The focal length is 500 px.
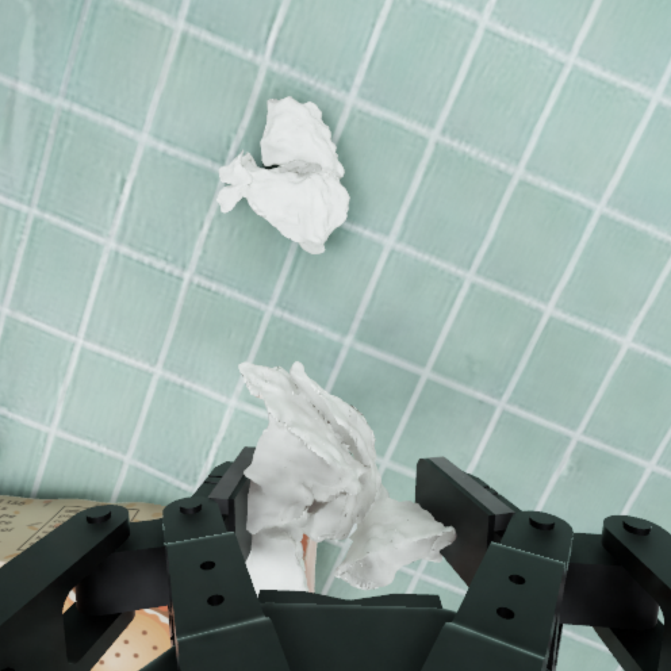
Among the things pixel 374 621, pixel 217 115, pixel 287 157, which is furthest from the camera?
pixel 217 115

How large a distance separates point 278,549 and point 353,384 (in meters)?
0.110

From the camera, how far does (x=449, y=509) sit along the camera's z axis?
127 mm

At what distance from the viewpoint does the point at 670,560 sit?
93 mm

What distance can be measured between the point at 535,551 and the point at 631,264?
0.564 ft

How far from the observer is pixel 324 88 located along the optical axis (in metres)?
0.212

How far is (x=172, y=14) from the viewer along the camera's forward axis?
0.209 metres

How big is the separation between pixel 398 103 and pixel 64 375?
0.194m

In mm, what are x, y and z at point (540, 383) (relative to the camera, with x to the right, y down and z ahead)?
(94, 22, 231)

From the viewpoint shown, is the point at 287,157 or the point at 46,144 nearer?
the point at 287,157

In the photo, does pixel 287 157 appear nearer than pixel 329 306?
Yes

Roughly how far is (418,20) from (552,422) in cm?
18.3

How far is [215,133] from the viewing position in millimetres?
215

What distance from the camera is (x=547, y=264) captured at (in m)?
0.223

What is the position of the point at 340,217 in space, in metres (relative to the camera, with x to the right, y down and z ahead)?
(0.002, -0.046, 0.196)

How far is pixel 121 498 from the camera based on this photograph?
0.789 feet

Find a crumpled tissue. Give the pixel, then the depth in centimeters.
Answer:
[311, 438], 12.7 centimeters

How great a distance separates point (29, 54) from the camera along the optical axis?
0.693 feet
